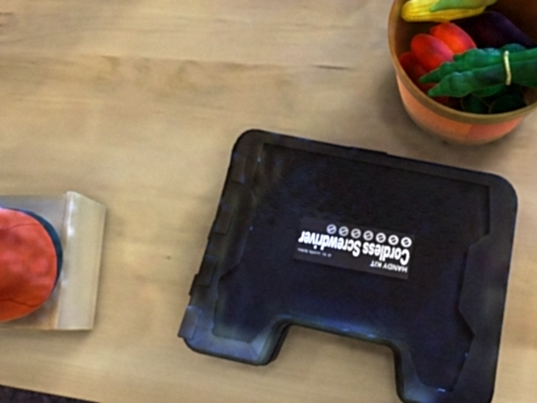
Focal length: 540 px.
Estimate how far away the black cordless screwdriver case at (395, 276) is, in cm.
39.3
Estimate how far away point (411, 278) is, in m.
0.39
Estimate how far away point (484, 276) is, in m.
0.38
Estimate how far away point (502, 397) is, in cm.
41.7
